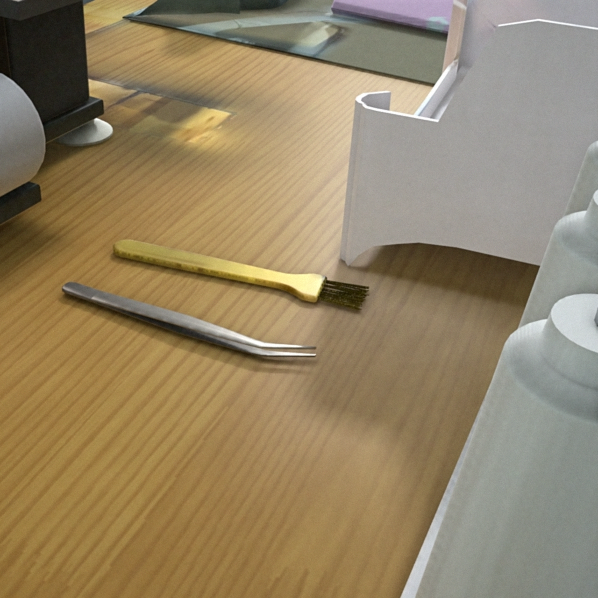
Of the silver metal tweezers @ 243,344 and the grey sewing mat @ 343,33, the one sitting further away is the grey sewing mat.
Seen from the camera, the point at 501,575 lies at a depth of 18.4 cm.
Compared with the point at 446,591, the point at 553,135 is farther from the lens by 15.5 cm.
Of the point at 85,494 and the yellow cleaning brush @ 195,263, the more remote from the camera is the yellow cleaning brush @ 195,263.
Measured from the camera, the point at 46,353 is 34.9 cm away.
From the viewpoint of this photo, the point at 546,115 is 35.2 cm away.
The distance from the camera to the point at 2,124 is 37.7 cm.
